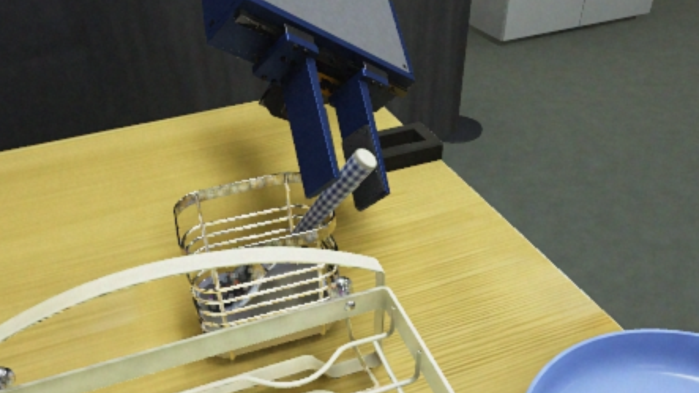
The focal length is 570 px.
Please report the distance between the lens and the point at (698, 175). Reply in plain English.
1929 mm.
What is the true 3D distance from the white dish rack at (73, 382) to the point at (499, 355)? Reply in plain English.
Straight line: 275 mm.
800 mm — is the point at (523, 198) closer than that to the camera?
No
